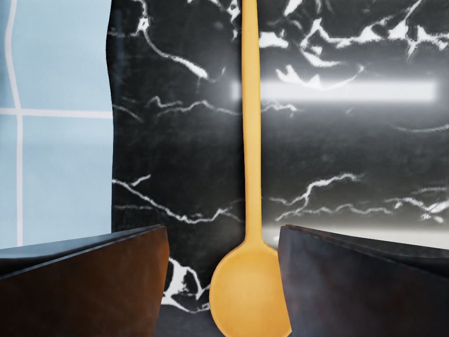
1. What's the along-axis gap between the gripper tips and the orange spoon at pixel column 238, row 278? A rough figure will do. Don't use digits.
Four centimetres.
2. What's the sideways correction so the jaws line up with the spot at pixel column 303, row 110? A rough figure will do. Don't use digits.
Four centimetres to the right.
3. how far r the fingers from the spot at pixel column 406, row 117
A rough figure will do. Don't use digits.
Eleven centimetres.
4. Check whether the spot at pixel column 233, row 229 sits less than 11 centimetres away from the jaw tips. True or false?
True.
